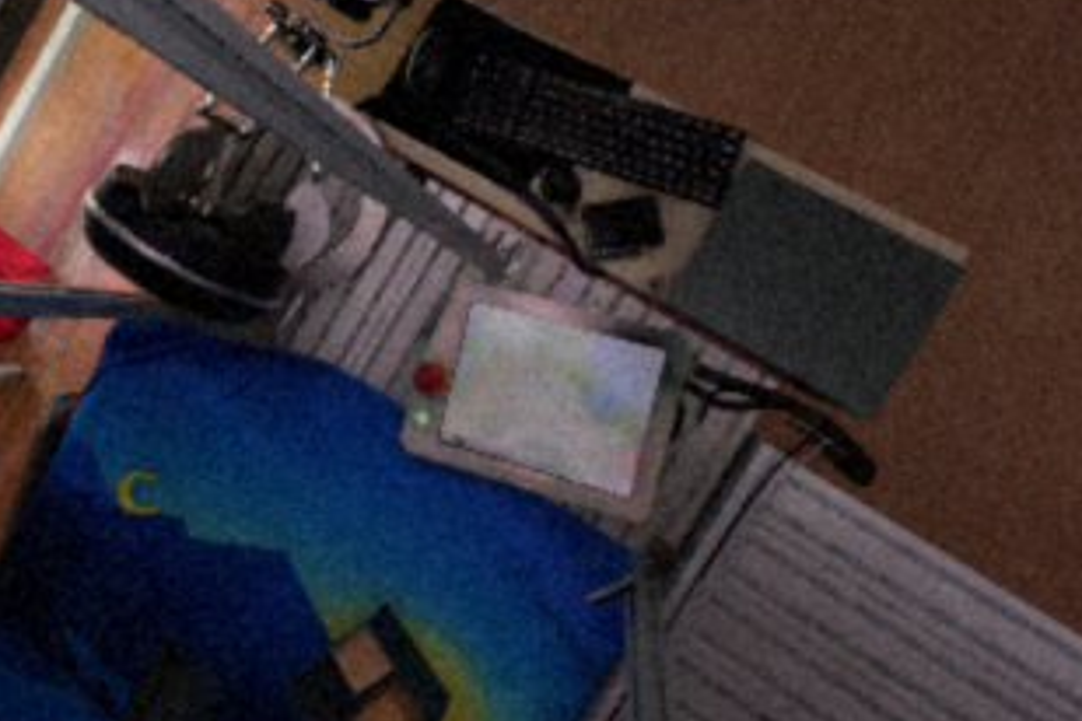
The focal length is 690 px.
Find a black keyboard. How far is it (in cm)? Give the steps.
Location: (516, 89)
Endpoints: (469, 86), (732, 171)
Size in pixels = sqrt((732 - 469)**2 + (171 - 86)**2) = 276 px
Actual size ~ 35.7 cm
Distance from the camera = focal length * actual size / size in pixels = 690 * 35.7 / 276 = 89.3 cm
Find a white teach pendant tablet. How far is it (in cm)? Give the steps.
Location: (544, 383)
Endpoints: (416, 365), (671, 431)
Size in pixels = sqrt((671 - 416)**2 + (431 - 365)**2) = 263 px
Actual size ~ 31.9 cm
Distance from the camera = focal length * actual size / size in pixels = 690 * 31.9 / 263 = 83.7 cm
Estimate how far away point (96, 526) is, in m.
0.996
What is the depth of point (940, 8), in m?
1.539
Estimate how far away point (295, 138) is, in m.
0.357
